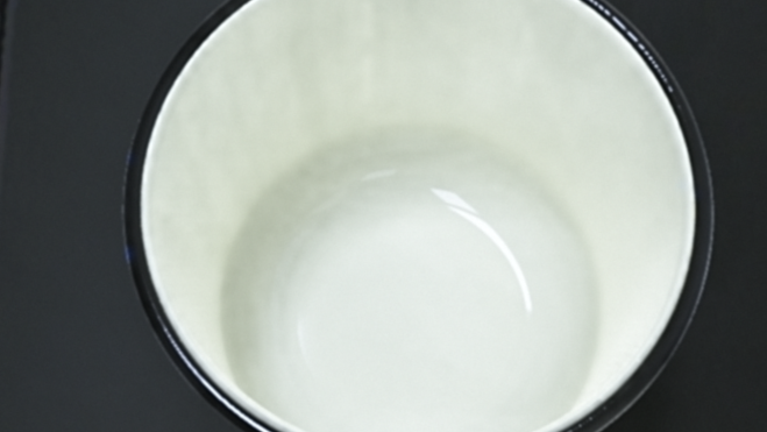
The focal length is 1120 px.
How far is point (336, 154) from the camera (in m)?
0.261
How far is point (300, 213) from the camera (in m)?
0.262
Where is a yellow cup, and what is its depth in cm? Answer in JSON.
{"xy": [455, 314], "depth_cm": 25.6}
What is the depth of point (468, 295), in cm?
25.8
